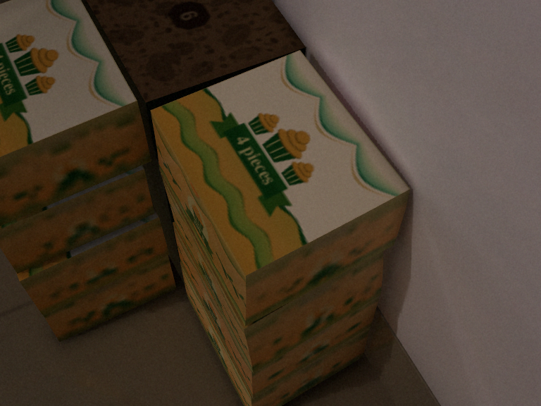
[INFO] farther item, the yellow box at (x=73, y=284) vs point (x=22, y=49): The yellow box at (x=73, y=284).
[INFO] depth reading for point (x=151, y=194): 72 cm.
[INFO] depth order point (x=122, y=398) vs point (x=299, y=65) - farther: Point (x=122, y=398).
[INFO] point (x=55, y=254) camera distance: 63 cm.
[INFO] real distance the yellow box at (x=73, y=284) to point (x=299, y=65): 27 cm.
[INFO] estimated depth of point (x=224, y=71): 56 cm.
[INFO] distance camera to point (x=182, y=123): 53 cm.
